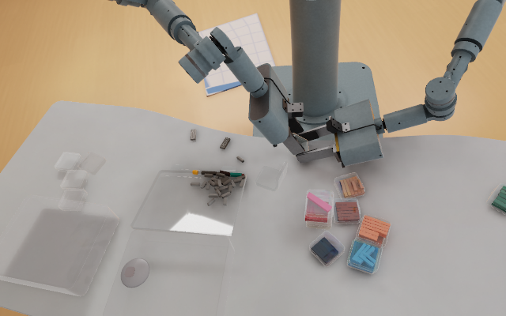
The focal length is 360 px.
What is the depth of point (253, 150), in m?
0.901
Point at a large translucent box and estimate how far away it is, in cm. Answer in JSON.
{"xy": [60, 248], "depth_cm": 73.9}
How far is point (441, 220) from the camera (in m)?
0.729
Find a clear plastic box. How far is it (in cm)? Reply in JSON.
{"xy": [186, 243], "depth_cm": 77.2}
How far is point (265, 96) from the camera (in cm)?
69.8
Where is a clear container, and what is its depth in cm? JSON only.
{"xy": [266, 182], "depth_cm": 83.9}
